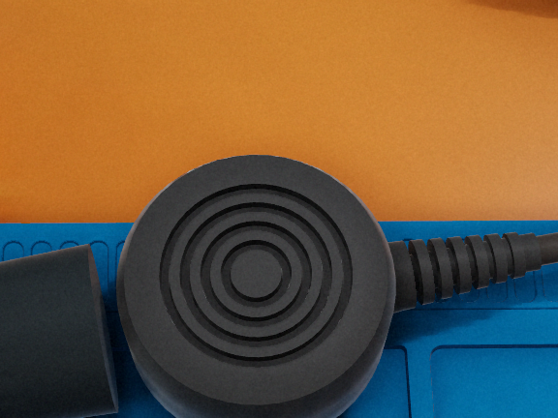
How much farther away does the surface at x=409, y=26 sit than the surface at x=203, y=288 (centimeters)? Leave out the unit.
6.4
What's the camera depth reading for the surface at x=65, y=368 (centimeters)? Leave out the unit.
27.9
What's the distance from my viewpoint to the surface at x=30, y=317 (centimeters)? Leave out the unit.
27.9
Let me know whether the surface at x=450, y=215 is farther from the camera than 45 centimetres.
no
